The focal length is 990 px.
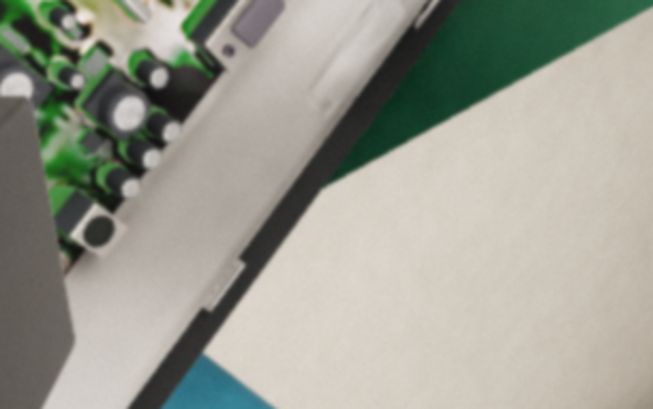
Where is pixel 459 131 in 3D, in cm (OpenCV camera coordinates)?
(22.7, -12.5, 168.5)

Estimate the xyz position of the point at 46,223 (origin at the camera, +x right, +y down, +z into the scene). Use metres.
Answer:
(-0.021, 0.001, 0.076)

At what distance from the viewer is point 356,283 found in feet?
5.408

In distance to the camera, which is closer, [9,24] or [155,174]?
[9,24]

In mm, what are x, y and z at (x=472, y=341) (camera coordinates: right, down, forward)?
(299, 282, 2008)

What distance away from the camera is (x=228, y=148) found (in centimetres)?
27.8

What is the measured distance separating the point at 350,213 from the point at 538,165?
525 mm

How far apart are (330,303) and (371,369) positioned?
0.744 feet

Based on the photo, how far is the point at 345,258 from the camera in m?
1.600

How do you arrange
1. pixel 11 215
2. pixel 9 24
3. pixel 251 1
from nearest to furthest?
pixel 11 215, pixel 9 24, pixel 251 1

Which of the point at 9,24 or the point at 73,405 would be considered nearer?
the point at 9,24

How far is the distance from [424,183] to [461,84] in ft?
4.315

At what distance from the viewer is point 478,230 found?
1.854 m

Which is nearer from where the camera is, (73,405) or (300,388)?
(73,405)

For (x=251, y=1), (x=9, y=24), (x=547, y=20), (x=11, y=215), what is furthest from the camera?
(x=547, y=20)

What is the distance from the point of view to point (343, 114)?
313mm

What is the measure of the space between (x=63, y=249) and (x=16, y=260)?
0.181 metres

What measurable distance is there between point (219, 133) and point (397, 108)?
88mm

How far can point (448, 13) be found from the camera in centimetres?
33.0

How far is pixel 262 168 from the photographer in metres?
0.291

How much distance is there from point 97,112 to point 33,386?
16.8 centimetres

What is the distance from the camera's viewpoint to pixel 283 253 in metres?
1.489

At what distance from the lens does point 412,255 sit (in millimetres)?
1732
